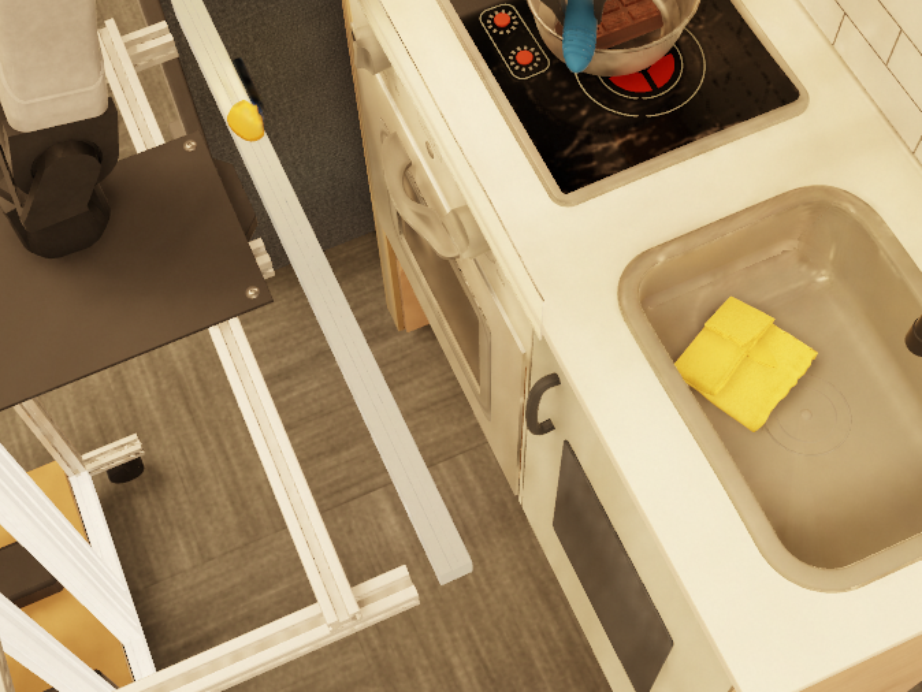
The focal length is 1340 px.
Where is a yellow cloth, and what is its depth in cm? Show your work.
Position in the image: (720, 369)
Opposite edges: (703, 329), (786, 394)
Size in pixels = √((786 - 703)² + (394 - 329)²) = 105 px
Real size ≈ 7.0 cm
Distance = focal length · real size / size in pixels = 1340 · 7.0 / 105 = 89.3 cm
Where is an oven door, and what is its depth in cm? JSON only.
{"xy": [402, 201], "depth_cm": 107.5}
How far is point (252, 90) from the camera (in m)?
0.91
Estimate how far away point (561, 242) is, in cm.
87.9
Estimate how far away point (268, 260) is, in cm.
87.1
